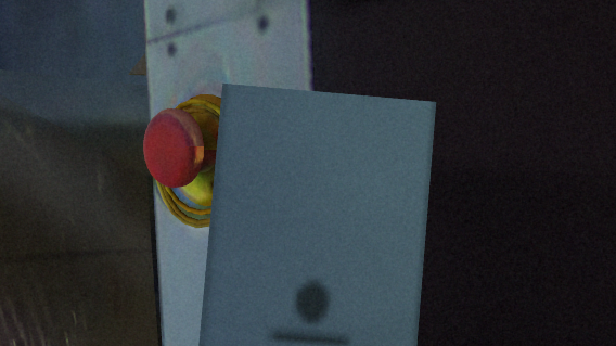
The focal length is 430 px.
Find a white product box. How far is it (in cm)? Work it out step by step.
Pixel: (299, 316)
Edges: (207, 256), (422, 274)
Apparent size = sqrt((422 - 207)^2 + (274 - 256)^2) = 216 px
Actual size: about 3.4 cm
Depth = focal length * actual size / apparent size = 430 * 3.4 / 216 = 6.8 cm
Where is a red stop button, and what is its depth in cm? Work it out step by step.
Pixel: (166, 131)
Edges: (173, 108), (173, 187)
Apparent size = 187 - 108 = 79 px
Actual size: about 4.2 cm
Depth = focal length * actual size / apparent size = 430 * 4.2 / 79 = 22.9 cm
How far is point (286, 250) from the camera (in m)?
0.067
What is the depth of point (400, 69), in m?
0.187
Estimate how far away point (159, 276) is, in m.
0.289
